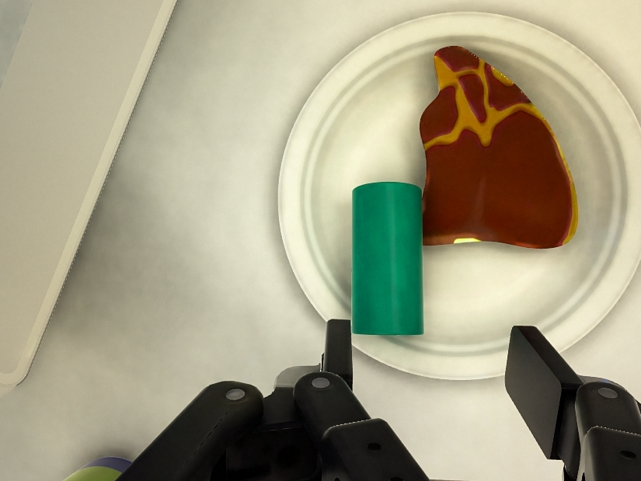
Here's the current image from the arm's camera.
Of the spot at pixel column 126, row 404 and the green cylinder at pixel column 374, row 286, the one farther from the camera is the spot at pixel column 126, row 404.
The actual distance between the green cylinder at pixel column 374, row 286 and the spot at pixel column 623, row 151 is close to 11.2 cm.
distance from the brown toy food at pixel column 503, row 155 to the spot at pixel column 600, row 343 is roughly 9.3 cm
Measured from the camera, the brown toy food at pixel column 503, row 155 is 21.1 cm away.
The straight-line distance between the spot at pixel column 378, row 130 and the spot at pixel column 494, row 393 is 12.8 cm.
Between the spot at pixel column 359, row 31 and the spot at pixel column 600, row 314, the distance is 15.9 cm.
